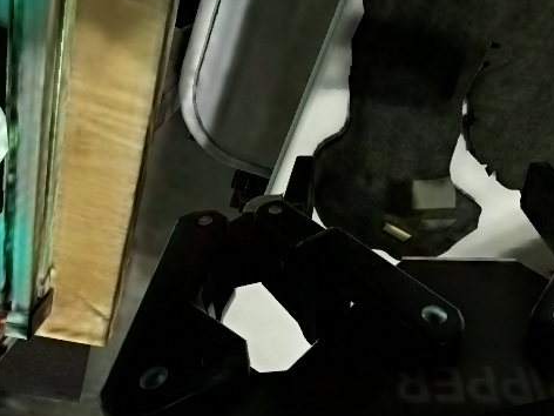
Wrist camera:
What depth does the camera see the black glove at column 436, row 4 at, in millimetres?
173mm
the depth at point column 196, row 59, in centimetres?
46.8cm
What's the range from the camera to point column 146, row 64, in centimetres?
36.5cm
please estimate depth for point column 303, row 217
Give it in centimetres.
11.2cm
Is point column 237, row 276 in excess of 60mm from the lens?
Yes
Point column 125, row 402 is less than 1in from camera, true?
No
